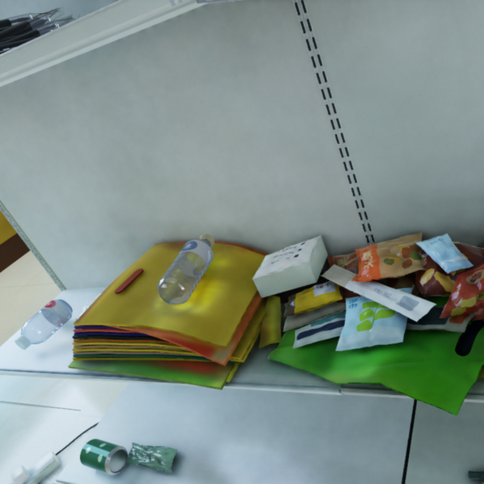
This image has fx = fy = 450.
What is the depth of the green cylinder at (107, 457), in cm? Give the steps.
Physical size ≈ 12.0 cm
Opposite edges: (81, 449), (125, 463)
Size in pixels = √((125 − 81)² + (463 − 449)²) = 46 px
Distance = focal length × physical size / size in pixels = 450 × 12.0 / 46 = 117.4 cm
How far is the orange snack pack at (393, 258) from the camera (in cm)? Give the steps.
Physical size ≈ 10.5 cm
Opposite edges: (358, 267), (420, 252)
Size in pixels = √((420 − 358)² + (267 − 252)²) = 64 px
Distance = focal length × physical size / size in pixels = 450 × 10.5 / 64 = 73.8 cm
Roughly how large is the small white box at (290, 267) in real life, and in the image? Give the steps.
Physical size ≈ 15.2 cm
Opposite edges: (253, 281), (327, 255)
Size in pixels = √((327 − 253)² + (281 − 255)²) = 78 px
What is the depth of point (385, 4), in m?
0.596
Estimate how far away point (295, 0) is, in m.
0.628
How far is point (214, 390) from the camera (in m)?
1.256
